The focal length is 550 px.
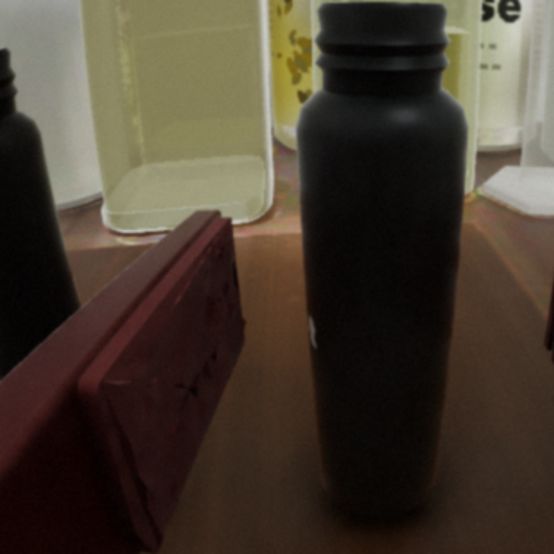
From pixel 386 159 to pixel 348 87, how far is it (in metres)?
0.010

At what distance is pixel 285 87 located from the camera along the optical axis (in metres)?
0.302

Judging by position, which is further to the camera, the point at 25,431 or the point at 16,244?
the point at 16,244

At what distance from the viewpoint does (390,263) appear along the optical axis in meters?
0.067

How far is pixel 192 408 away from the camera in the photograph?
0.061 meters

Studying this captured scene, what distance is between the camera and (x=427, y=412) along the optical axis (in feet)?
0.269

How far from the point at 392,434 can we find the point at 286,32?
258mm

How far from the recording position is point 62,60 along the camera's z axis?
0.757 feet

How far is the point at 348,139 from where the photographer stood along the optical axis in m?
0.061

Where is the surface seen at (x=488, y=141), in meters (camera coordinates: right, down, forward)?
(0.122, -0.079, 0.293)

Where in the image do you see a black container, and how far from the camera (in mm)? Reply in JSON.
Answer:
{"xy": [406, 139], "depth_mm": 60}

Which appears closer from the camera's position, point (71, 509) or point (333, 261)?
point (71, 509)

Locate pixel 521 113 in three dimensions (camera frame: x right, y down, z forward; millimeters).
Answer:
(141, -96, 288)

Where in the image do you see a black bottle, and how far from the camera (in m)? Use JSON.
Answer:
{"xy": [8, 226], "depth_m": 0.085}

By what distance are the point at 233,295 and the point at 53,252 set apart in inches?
1.52

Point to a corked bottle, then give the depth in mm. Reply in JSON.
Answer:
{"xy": [186, 132], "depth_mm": 206}

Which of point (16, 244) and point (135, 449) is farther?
point (16, 244)

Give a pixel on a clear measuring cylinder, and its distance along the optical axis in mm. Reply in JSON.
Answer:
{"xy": [550, 132], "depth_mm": 213}

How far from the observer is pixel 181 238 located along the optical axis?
6.9 cm

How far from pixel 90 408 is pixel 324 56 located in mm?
48

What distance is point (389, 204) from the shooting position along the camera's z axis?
0.063 meters
